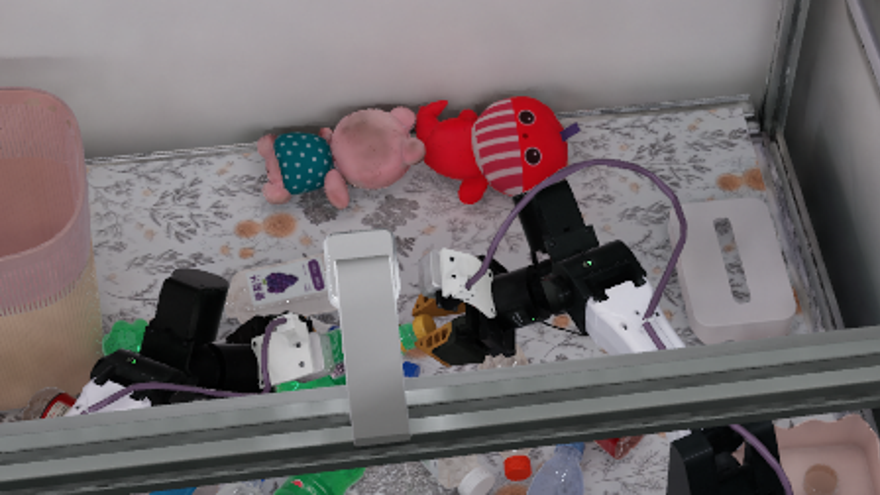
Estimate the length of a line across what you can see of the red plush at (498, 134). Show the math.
Actual span ~ 11.3 cm
Endpoints: (497, 102), (501, 192)
Apparent span = sqrt((501 - 497)**2 + (192 - 102)**2) = 90 px
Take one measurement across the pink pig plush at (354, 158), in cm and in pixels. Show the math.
Actual span ~ 20.1 cm
Endpoints: (267, 182), (422, 141)
Apparent span = sqrt((422 - 267)**2 + (182 - 141)**2) = 160 px
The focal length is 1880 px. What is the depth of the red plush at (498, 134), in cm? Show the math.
Depth = focal length * actual span / apparent span = 1880 * 11.3 / 90 = 236.0 cm
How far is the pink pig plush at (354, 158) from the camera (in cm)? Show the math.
Depth = focal length * actual span / apparent span = 1880 * 20.1 / 160 = 236.2 cm
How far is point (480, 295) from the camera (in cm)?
182.6
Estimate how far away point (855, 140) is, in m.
2.413
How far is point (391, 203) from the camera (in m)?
2.371
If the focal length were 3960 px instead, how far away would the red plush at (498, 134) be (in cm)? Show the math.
Depth = focal length * actual span / apparent span = 3960 * 11.3 / 90 = 497.2 cm
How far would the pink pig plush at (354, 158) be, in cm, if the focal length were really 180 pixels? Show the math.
Depth = focal length * actual span / apparent span = 180 * 20.1 / 160 = 22.6 cm
